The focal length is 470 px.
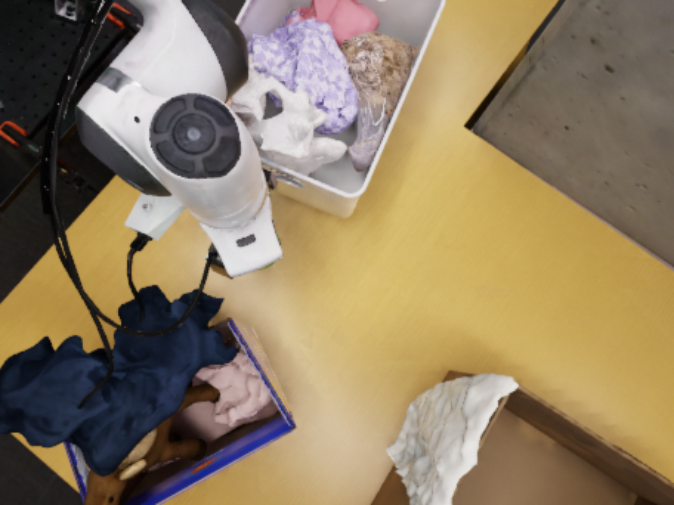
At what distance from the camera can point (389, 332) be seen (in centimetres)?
81.6

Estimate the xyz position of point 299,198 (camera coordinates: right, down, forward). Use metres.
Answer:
(-0.067, -0.095, 0.826)

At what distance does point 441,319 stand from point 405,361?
95mm

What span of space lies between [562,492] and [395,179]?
1.941ft

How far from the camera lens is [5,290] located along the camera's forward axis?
59.80 inches

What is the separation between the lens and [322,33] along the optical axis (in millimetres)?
755

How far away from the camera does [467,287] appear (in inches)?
33.02

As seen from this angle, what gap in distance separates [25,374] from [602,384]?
85.4cm

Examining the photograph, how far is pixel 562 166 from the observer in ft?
2.69

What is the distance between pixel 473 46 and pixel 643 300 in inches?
22.25

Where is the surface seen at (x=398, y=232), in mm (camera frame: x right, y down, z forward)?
(110, -36, 851)

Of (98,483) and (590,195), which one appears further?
(590,195)

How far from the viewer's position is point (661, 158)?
0.68 m

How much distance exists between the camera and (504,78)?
165.8 centimetres

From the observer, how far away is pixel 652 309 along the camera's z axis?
0.85 meters

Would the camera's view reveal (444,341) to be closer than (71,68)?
No

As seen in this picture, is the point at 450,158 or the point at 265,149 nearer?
the point at 265,149
